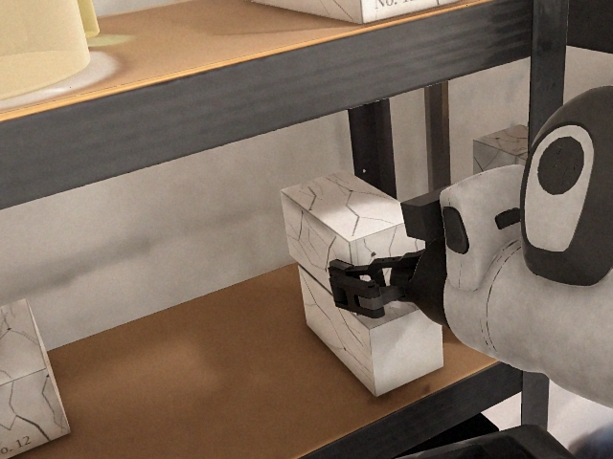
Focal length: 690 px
- depth of point (360, 363): 64 centimeters
- camera depth of point (463, 320): 46 centimeters
- farther target (point (350, 102), point (572, 32)): point (572, 32)
- camera range to point (0, 151): 38 centimeters
- point (134, 139)-point (474, 392) closer to camera: point (134, 139)
- distance from point (134, 139) to point (0, 151): 8 centimeters
